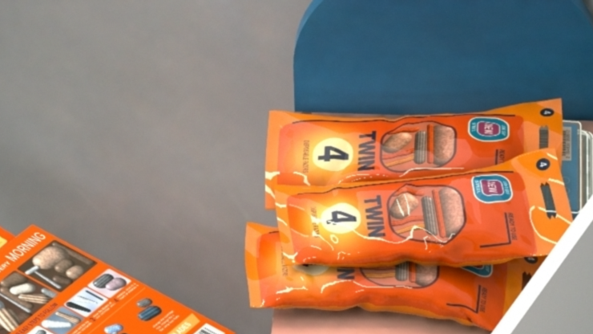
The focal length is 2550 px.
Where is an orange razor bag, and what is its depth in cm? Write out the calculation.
Position in the image: (363, 234)
Opposite edges: (280, 238), (568, 199)
Size in pixels = sqrt((568 - 280)**2 + (238 - 199)**2) = 291 px
True size ~ 17.5 cm
Distance = focal length * true size / size in pixels = 2550 * 17.5 / 291 = 153.4 cm
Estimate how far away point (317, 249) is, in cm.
154.0
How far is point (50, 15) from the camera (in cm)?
192.0
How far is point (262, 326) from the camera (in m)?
2.037
